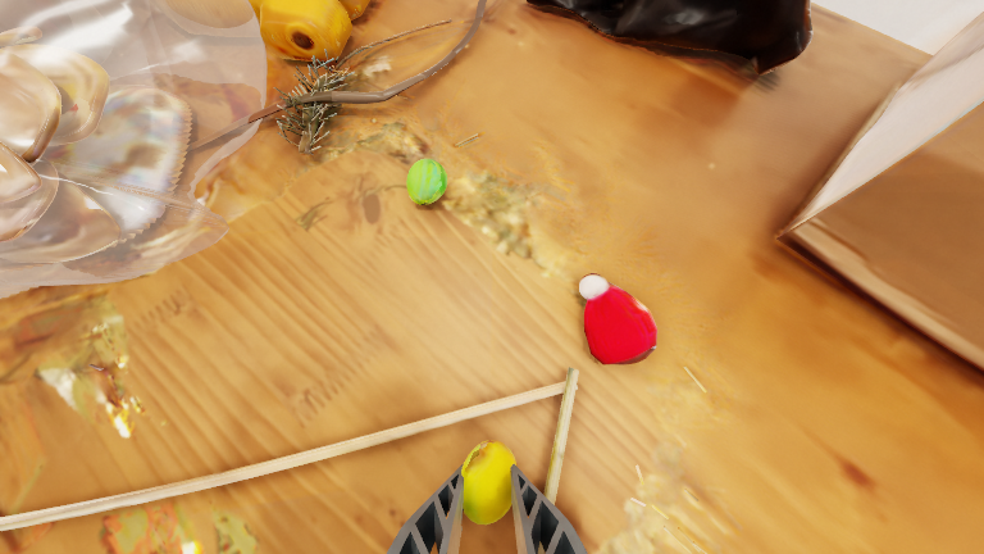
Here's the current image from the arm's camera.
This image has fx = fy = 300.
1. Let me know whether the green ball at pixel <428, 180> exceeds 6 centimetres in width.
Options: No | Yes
No
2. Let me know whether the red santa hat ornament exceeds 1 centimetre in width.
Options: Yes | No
Yes
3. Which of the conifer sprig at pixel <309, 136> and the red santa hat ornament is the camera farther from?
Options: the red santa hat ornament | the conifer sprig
the conifer sprig
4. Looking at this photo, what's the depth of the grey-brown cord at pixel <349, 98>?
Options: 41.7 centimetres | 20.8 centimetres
20.8 centimetres
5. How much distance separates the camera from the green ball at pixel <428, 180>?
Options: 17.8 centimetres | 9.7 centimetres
17.8 centimetres
